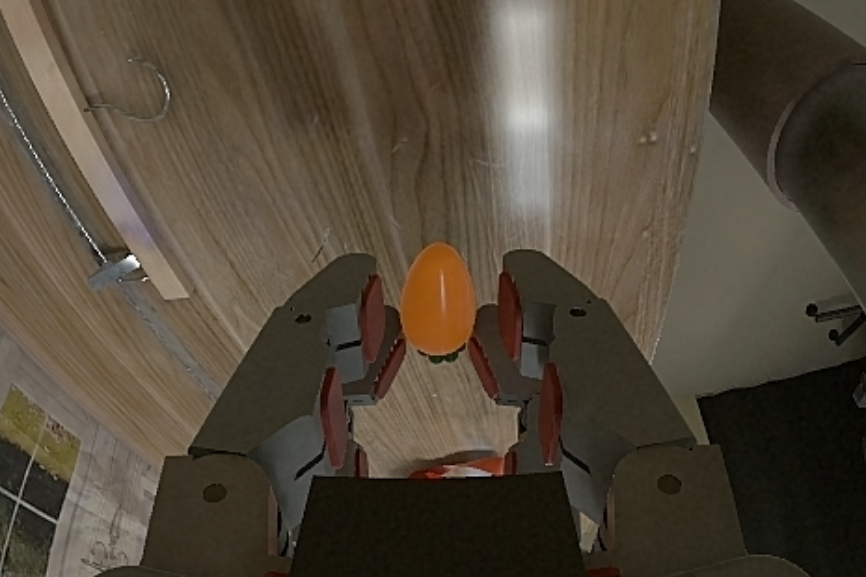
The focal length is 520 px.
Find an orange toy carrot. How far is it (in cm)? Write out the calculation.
Pixel: (436, 295)
Endpoints: (400, 304), (474, 304)
Apparent size = 474 − 400 = 74 px
True size ≈ 3.3 cm
Depth = focal length × true size / apparent size = 520 × 3.3 / 74 = 23.2 cm
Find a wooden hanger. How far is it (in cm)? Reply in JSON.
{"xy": [97, 155], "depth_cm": 29.5}
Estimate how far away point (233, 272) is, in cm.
38.9
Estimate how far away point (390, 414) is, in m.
0.539
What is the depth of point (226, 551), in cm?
8.3
